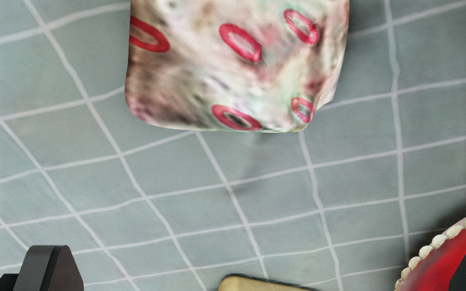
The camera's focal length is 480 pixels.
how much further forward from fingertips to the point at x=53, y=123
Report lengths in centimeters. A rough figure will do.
12 cm

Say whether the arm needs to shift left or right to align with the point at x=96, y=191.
left

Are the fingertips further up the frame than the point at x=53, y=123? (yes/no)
no

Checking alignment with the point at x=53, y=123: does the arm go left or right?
left

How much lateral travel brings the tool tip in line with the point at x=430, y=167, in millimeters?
right: 100 mm

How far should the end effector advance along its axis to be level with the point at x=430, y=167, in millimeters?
118 mm

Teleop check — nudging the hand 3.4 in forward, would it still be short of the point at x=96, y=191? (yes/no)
yes

